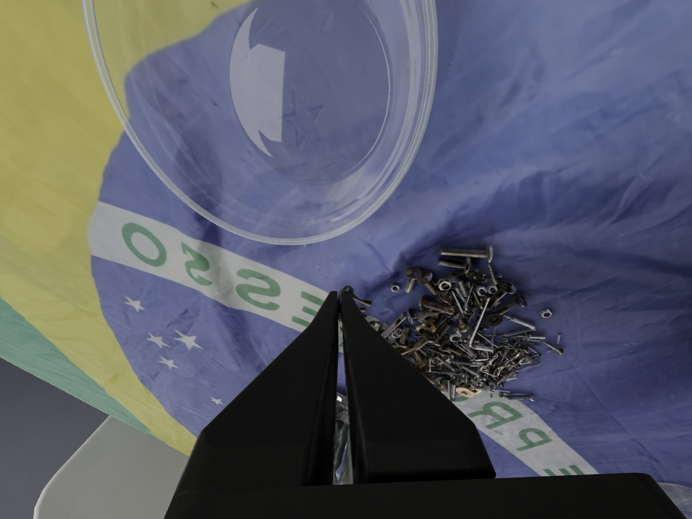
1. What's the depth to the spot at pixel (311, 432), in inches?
Close to 1.6 inches.
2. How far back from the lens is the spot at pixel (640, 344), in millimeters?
Approximately 191 millimeters.
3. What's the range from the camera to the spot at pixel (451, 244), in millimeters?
I'd say 172 millimeters.
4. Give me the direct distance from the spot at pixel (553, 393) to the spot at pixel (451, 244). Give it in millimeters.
Just about 199 millimeters.
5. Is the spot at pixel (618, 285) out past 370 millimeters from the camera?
no
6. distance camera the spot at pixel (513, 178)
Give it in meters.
0.145 meters.
